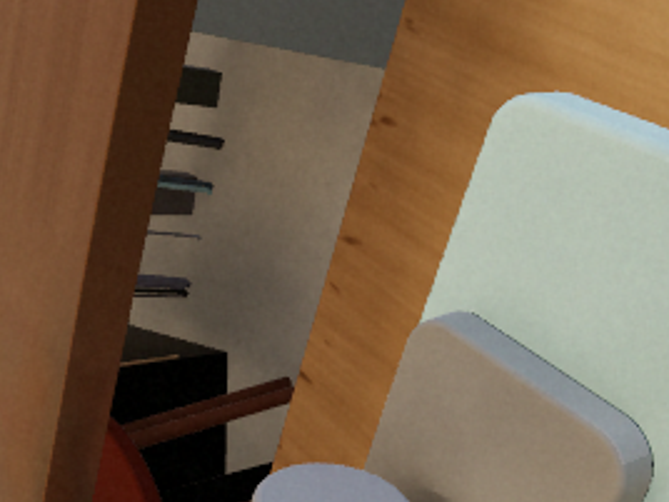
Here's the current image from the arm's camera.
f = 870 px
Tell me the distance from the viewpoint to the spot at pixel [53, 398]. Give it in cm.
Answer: Depth: 24.3 cm.
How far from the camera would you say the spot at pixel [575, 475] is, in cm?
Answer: Close to 12.8 cm.
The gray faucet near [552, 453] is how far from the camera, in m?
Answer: That's 0.131 m.
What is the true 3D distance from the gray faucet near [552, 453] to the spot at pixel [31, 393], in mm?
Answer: roughly 166 mm
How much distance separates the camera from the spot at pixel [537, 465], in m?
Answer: It's roughly 0.134 m from the lens.
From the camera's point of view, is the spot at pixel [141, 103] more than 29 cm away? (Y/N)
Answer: N.
